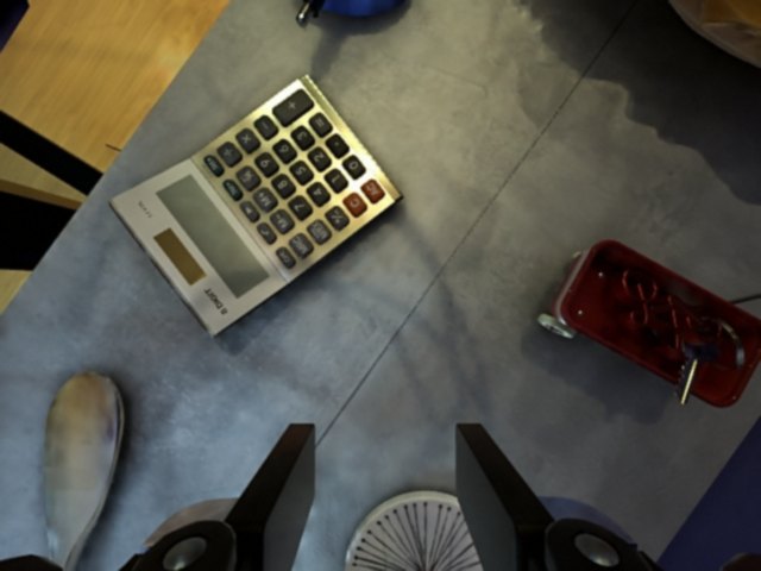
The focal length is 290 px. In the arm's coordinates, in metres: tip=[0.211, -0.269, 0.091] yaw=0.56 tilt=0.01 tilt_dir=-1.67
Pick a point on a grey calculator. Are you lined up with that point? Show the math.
Grey calculator: at (282, 227)
Spot straight below the gripper: (383, 362)
Error right in the image ≈ -0.061 m
Error up in the image ≈ 0.085 m
Image right, in the arm's axes = (cos(yaw), sin(yaw)) = (cos(0.56), sin(0.56)) = (0.847, 0.531)
Image up, in the arm's axes = (-sin(yaw), cos(yaw)) = (-0.531, 0.847)
Move = error right × image right + error up × image up = -0.061 × (0.847, 0.531) + 0.085 × (-0.531, 0.847) = (-0.097, 0.040) m
Target = tip + move = (0.211, -0.269) + (-0.097, 0.040) = (0.114, -0.229) m
Length of the move = √((-0.097)² + 0.040²) = 0.105 m
Lined up (within 0.02 m)? 0.105 ≥ 0.02, so no
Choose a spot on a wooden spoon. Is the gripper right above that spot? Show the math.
Wooden spoon: at (80, 441)
Spot straight below the gripper: (383, 362)
Error right in the image ≈ -0.195 m
Error up in the image ≈ -0.050 m
Image right, in the arm's axes = (cos(yaw), sin(yaw)) = (cos(0.56), sin(0.56)) = (0.847, 0.531)
Image up, in the arm's axes = (-sin(yaw), cos(yaw)) = (-0.531, 0.847)
Move = error right × image right + error up × image up = -0.195 × (0.847, 0.531) + (-0.050) × (-0.531, 0.847) = (-0.139, -0.146) m
Target = tip + move = (0.211, -0.269) + (-0.139, -0.146) = (0.072, -0.415) m
Length of the move = √((-0.139)² + (-0.146)²) = 0.202 m
Lined up (within 0.02 m)? 0.202 ≥ 0.02, so no
